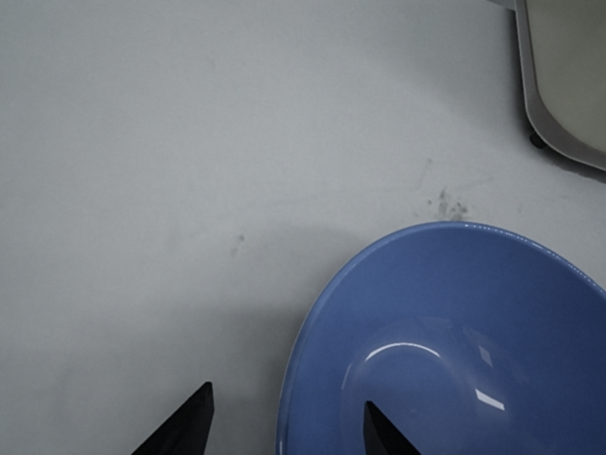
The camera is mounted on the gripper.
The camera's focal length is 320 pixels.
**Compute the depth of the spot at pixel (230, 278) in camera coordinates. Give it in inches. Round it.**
6 inches

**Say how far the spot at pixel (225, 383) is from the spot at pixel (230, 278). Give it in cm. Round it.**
4 centimeters

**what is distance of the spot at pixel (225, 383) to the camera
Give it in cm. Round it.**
13 centimeters

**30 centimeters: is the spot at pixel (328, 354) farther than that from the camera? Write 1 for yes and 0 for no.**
0

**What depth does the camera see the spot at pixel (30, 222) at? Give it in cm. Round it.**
14 centimeters

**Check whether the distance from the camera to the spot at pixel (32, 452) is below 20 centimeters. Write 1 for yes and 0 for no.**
1

